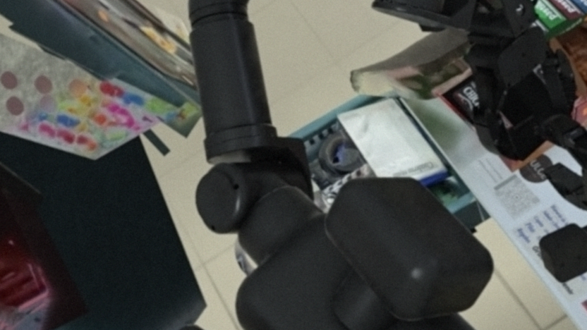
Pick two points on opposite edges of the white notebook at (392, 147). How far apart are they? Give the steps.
Real size ≈ 10.4 cm
Edges: (370, 166), (418, 127)
Apparent size = √((418 - 370)² + (166 - 127)²) = 62 px
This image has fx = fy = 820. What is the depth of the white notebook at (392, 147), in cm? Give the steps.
Depth = focal length · real size / apparent size = 820 · 10.4 / 62 = 137.5 cm
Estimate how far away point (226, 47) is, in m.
1.002
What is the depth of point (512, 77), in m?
0.979
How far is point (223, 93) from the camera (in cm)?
99.3
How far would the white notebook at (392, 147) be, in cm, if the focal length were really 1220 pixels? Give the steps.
Depth = focal length · real size / apparent size = 1220 · 10.4 / 62 = 204.6 cm
